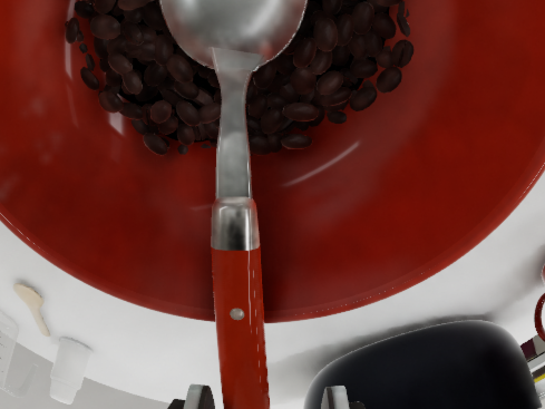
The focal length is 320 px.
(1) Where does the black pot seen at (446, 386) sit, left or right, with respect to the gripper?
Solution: right
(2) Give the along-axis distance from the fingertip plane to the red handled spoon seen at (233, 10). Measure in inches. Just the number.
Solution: 1.3
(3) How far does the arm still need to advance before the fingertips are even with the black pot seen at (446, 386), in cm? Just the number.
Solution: 4.3
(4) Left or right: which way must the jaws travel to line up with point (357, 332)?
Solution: right
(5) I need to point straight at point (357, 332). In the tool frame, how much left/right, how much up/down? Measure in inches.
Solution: 2.7 right; 3.7 down
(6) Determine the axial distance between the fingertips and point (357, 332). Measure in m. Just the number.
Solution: 0.107
